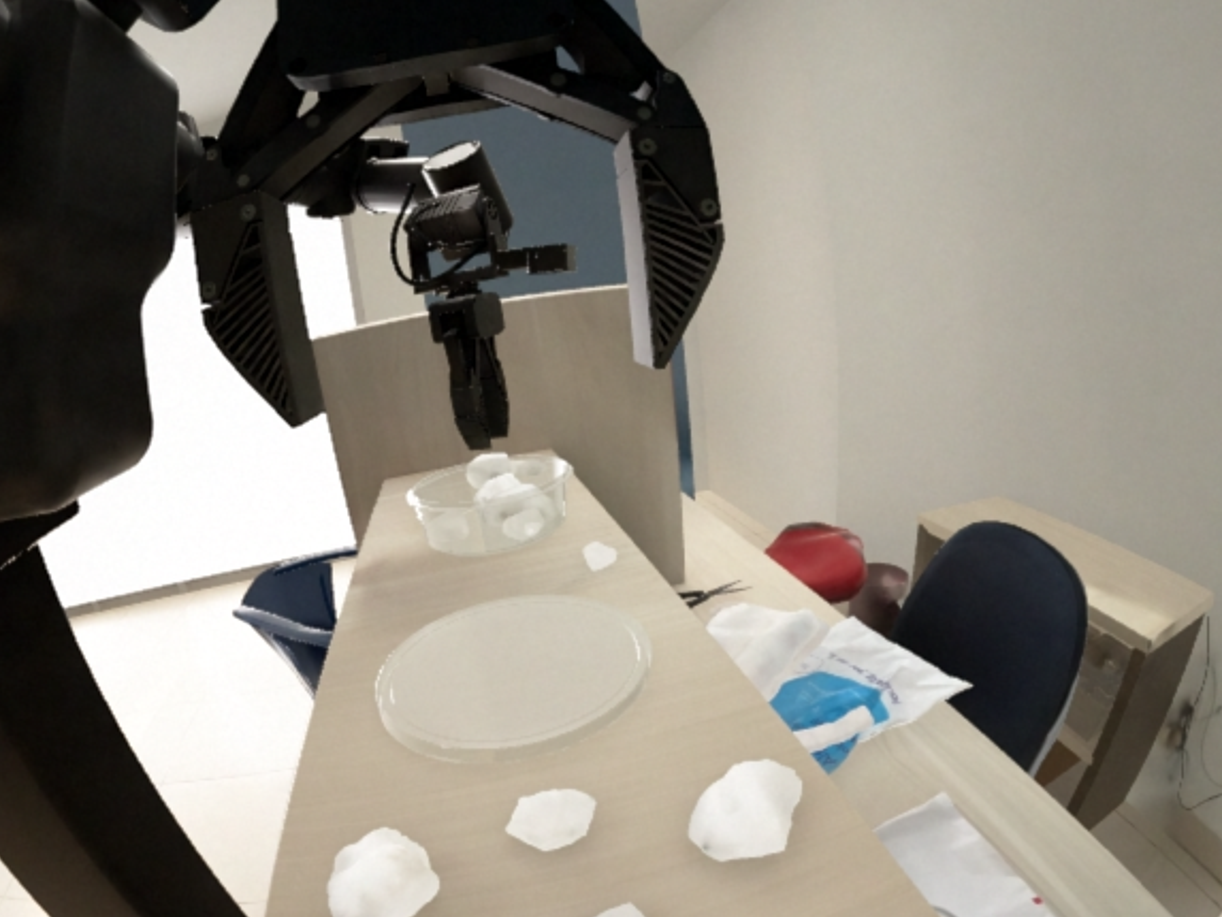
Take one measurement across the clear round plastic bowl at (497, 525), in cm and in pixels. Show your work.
Physical size ~ 13.2 cm
Opposite edges: (420, 520), (567, 491)
Size in the image = sqrt((567 - 420)**2 + (520 - 491)**2) = 150 px
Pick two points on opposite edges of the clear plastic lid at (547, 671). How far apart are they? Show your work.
Physical size ~ 15.2 cm
Opposite edges: (377, 706), (652, 651)
Size in the image = sqrt((652 - 377)**2 + (706 - 651)**2) = 280 px
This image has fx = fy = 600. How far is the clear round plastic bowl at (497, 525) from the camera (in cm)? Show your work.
Distance = focal length * physical size / size in the image = 600 * 13.2 / 150 = 52.8 cm
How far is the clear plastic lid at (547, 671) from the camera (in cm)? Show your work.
Distance = focal length * physical size / size in the image = 600 * 15.2 / 280 = 32.6 cm
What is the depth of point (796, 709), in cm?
62.3
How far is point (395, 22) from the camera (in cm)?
10.7
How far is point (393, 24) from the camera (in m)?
0.11
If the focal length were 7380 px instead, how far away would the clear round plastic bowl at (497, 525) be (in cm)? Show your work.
Distance = focal length * physical size / size in the image = 7380 * 13.2 / 150 = 649.4 cm
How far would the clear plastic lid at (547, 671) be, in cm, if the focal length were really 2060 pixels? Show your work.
Distance = focal length * physical size / size in the image = 2060 * 15.2 / 280 = 111.8 cm
